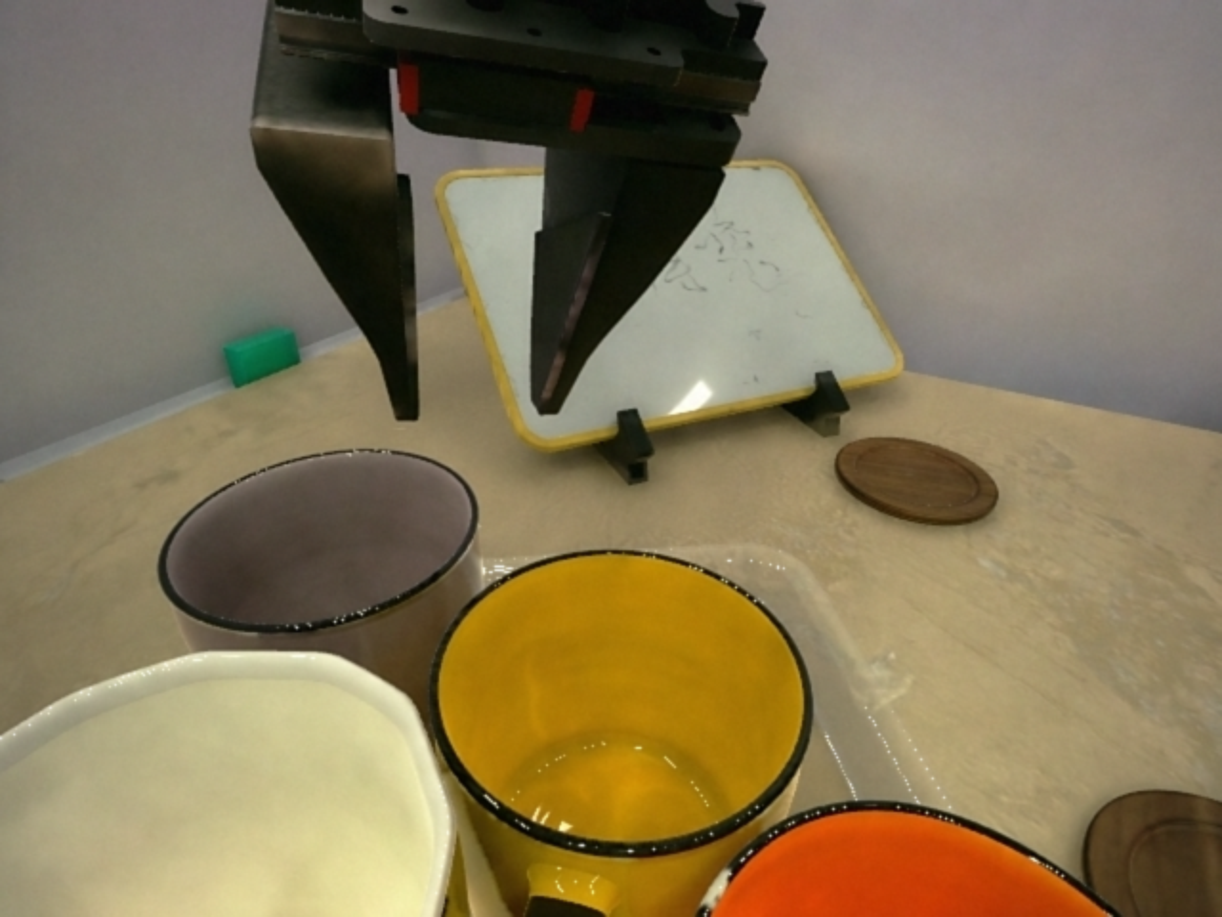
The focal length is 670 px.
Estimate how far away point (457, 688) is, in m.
0.168
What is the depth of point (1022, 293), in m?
0.524
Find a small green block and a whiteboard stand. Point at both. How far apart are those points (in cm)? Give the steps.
Small green block: at (264, 350), depth ≈ 50.0 cm
Whiteboard stand: at (632, 453), depth ≈ 37.5 cm
Difference in the image plane ≈ 28.2 cm
Depth difference = 50.0 − 37.5 = 12.5 cm
Total distance = √(difference in the image plane² + depth difference²) = √(28.2² + 12.5²) = 30.8 cm
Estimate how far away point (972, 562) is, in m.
0.337
